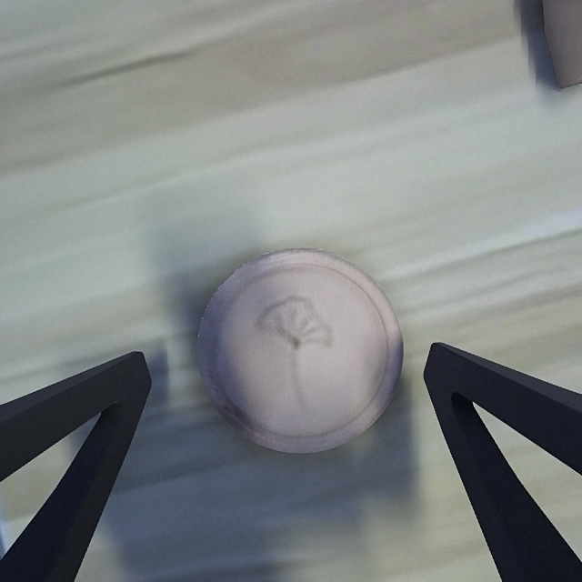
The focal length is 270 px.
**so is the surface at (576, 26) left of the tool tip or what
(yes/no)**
No

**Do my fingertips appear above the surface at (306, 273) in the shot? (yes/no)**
No.

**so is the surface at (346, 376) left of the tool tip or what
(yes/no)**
No

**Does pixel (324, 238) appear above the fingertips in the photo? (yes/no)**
Yes.

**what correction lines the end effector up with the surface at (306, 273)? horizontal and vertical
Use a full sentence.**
The end effector points straight at the surface at (306, 273) after shifting 0.007 m right and 0.020 m up.

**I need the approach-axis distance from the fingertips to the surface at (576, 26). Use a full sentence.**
Along the gripper's pointing direction, the surface at (576, 26) lies ahead of the fingertips by 0.064 m.

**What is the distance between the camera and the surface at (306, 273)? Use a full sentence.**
The surface at (306, 273) appears at a camera distance of 0.102 m.

